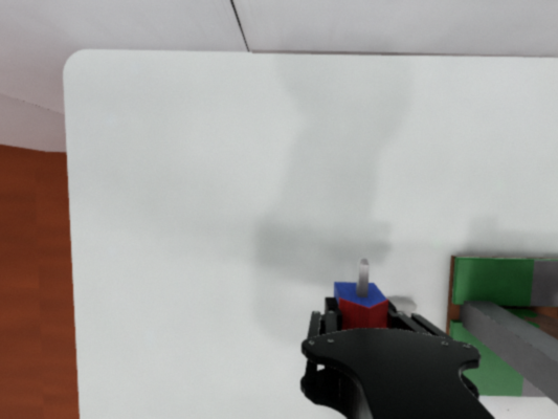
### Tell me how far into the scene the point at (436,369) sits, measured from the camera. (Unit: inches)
3.9 in

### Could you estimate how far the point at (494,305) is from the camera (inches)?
7.9 in

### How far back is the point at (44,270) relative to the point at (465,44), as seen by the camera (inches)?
36.1 in

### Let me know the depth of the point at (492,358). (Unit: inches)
8.3 in

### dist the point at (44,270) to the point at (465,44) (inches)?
59.9 in

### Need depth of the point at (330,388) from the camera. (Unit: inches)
4.5 in

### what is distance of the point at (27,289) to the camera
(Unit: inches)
44.2 in

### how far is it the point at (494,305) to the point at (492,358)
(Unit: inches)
2.3 in

